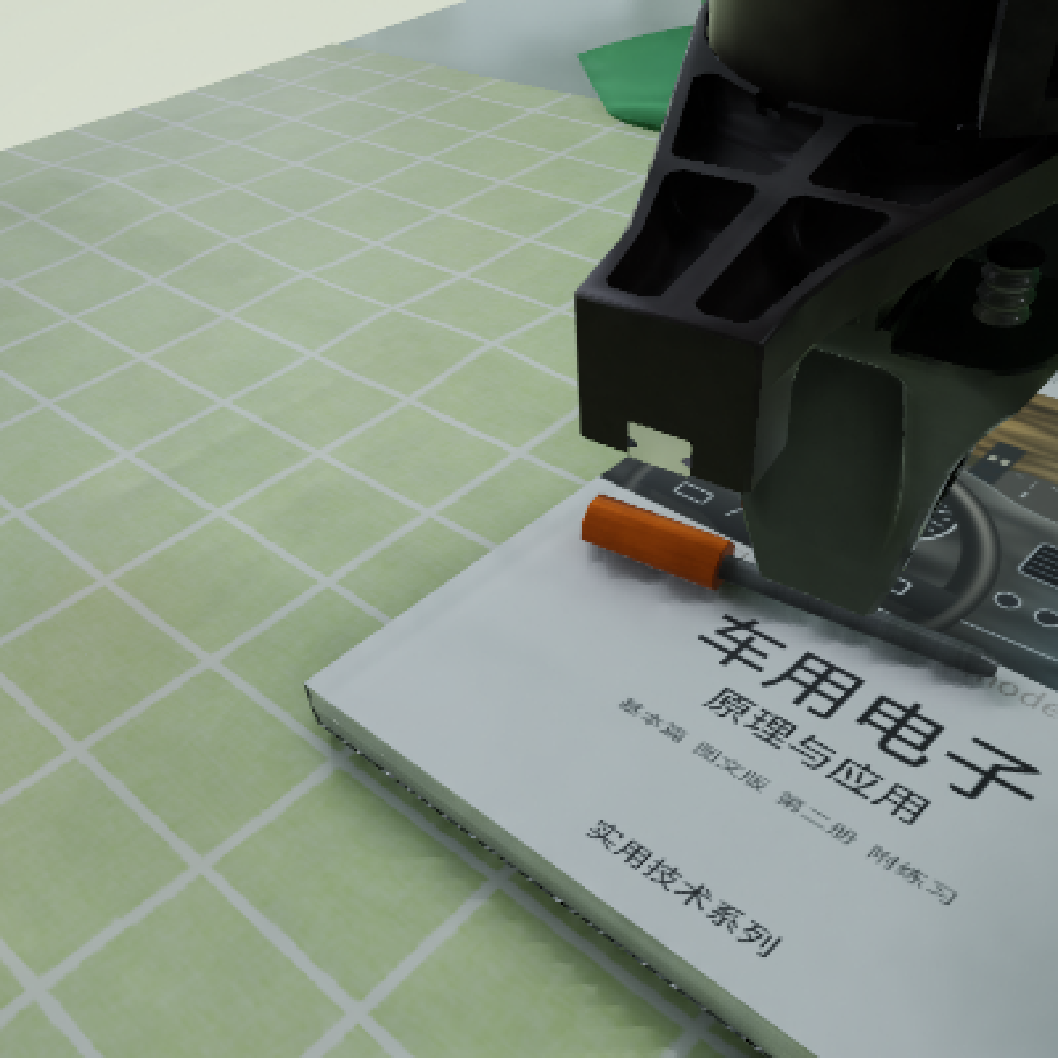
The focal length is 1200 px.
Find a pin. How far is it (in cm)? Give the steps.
Pixel: (659, 532)
Endpoints: (584, 514), (996, 668)
Apparent span = √((996 − 584)² + (668 − 514)²) = 440 px
True span ≈ 9.3 cm
Distance from the camera = focal length × true span ÷ apparent span = 1200 × 9.3 ÷ 440 = 25.4 cm
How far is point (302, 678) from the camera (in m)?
0.289
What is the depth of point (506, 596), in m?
0.281
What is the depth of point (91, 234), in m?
0.509
